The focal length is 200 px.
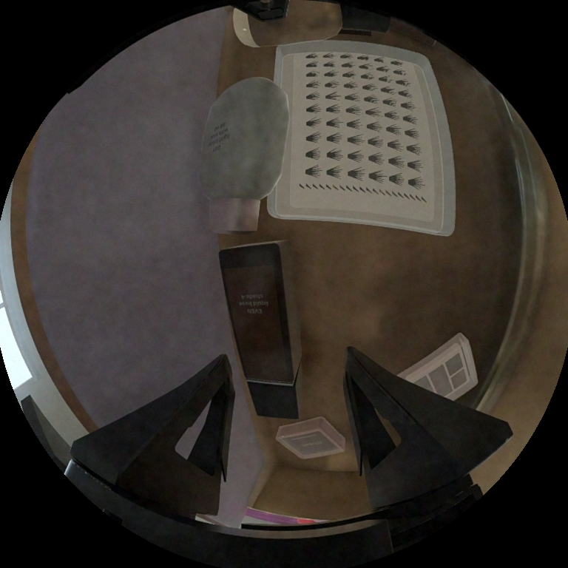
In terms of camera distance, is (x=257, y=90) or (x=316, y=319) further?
(x=316, y=319)

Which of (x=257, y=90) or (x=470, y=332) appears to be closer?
(x=257, y=90)

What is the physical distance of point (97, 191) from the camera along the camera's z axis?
44 mm

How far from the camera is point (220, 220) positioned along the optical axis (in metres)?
0.088

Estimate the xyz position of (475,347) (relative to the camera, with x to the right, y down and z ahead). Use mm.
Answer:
(150, 50, 100)

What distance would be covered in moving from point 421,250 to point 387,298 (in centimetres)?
3.6

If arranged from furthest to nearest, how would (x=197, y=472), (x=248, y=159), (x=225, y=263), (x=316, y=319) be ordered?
(x=316, y=319) → (x=225, y=263) → (x=248, y=159) → (x=197, y=472)

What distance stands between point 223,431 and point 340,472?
231 millimetres

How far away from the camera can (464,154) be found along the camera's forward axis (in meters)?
0.071

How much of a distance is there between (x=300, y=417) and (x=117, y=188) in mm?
204

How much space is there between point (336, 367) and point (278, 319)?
2.71 inches

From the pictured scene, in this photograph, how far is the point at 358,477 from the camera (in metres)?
0.158

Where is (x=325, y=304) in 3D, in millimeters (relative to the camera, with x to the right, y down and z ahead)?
(25, 12, 121)

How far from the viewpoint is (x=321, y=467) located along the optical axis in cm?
17.8

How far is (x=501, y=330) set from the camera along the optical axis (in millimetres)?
90

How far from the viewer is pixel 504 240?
0.077 meters

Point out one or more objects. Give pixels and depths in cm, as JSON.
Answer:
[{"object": "dark brown foundation bottle", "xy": [271, 349], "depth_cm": 10.0}, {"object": "pink blush compact", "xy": [319, 433], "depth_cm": 13.5}, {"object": "pale green lotion bottle", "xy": [231, 168], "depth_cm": 7.3}, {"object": "false eyelash tray", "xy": [376, 127], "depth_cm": 7.4}]

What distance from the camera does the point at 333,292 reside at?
0.385 feet
